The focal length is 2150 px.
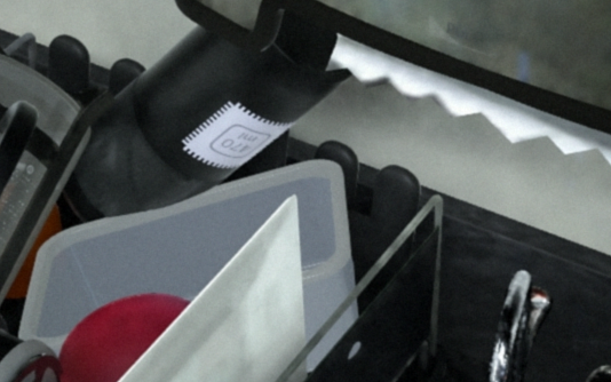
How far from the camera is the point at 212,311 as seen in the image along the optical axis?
99.8 cm

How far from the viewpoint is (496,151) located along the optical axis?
4.003 ft

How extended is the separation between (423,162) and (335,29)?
316 millimetres

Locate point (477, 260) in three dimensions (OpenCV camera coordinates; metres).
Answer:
(0.100, 0.040, 1.252)

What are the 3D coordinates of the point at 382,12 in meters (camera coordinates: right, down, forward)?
(0.033, -0.077, 0.928)

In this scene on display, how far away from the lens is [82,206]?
1.206 m

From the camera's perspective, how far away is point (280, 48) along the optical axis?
1098 mm

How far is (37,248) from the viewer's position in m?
1.217

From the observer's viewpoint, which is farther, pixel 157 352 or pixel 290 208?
pixel 290 208

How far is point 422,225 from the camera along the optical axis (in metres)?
1.258

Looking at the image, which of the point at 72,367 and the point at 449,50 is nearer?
the point at 449,50

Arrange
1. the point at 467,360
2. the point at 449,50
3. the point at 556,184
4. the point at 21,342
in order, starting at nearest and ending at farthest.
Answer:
1. the point at 449,50
2. the point at 21,342
3. the point at 556,184
4. the point at 467,360

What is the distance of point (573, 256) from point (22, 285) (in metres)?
0.315

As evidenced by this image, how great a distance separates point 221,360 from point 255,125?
0.521 feet

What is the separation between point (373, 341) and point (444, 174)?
0.516ft

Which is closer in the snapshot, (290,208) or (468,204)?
(290,208)

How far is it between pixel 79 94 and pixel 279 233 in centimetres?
18.1

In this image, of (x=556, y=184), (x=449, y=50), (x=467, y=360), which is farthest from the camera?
(x=467, y=360)

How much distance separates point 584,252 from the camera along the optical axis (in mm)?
1223

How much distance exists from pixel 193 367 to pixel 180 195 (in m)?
0.197

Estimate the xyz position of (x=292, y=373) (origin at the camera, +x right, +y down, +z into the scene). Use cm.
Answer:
(-0.6, 9.0, 105.3)

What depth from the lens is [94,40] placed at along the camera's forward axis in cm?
133.3

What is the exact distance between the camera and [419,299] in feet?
3.836
